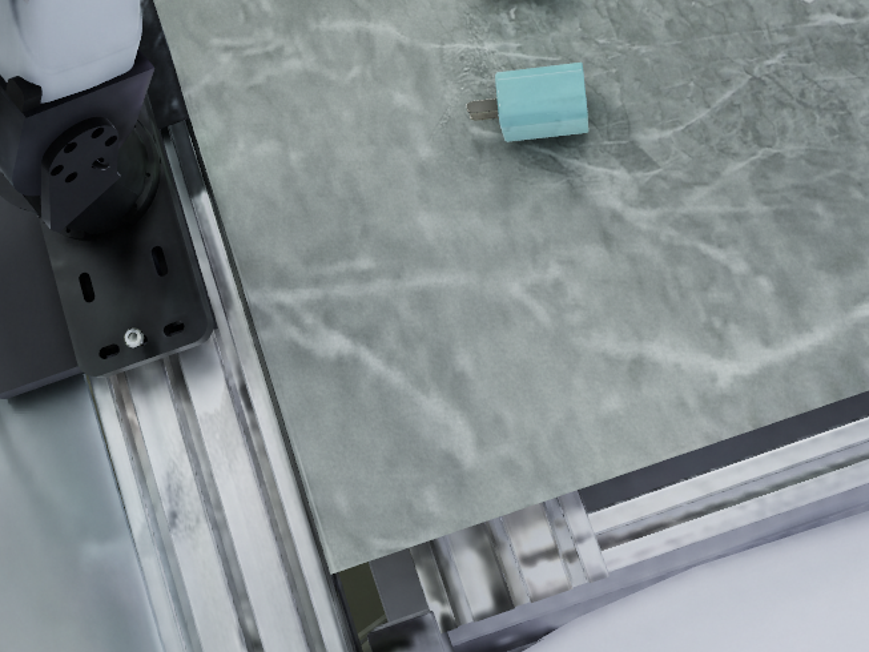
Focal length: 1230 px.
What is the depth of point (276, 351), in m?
0.627
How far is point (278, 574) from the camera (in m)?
0.607
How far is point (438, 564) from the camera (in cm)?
61.7
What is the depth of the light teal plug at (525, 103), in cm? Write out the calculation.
Actual size ~ 5.9 cm
Edge pixels: (467, 110), (585, 97)
Size in the image = sqrt((585 - 467)**2 + (110 - 97)**2) = 119 px
Depth = focal length * actual size / size in the image = 1230 * 5.9 / 119 = 61.0 cm
